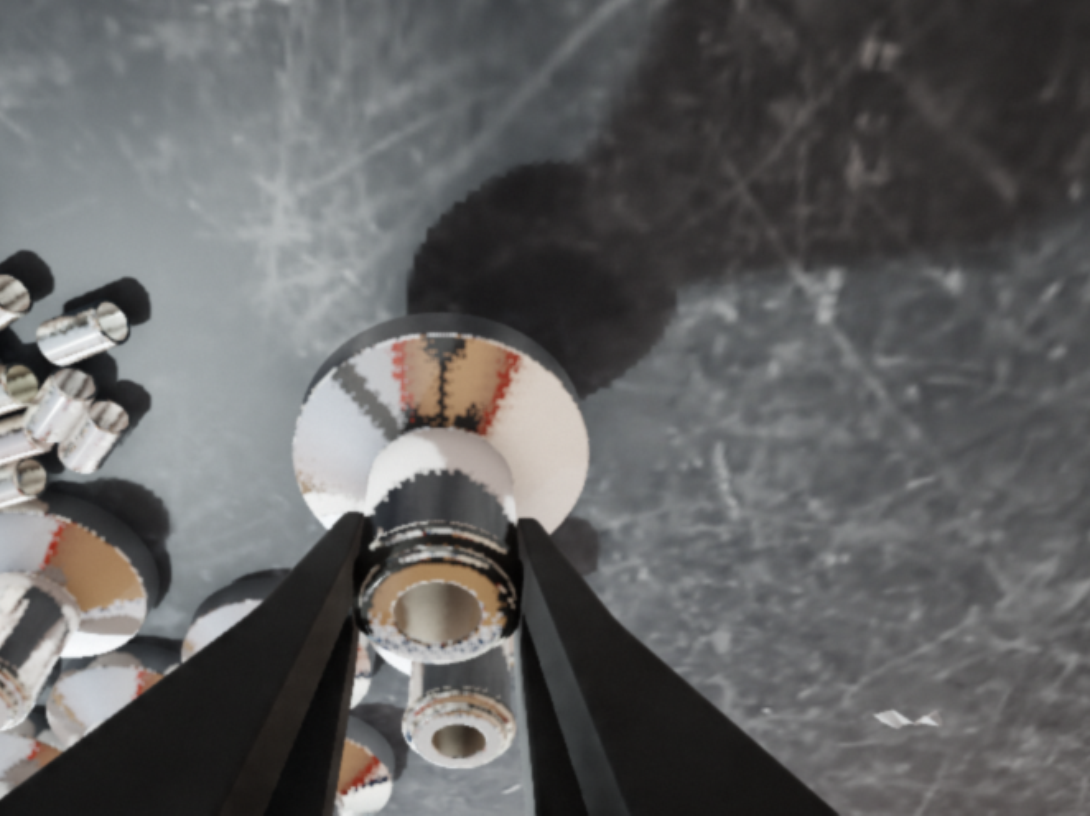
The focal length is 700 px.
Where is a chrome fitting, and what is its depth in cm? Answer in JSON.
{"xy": [394, 430], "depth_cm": 12.1}
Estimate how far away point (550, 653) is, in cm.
8.0
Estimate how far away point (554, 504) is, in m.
0.134
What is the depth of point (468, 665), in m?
0.168
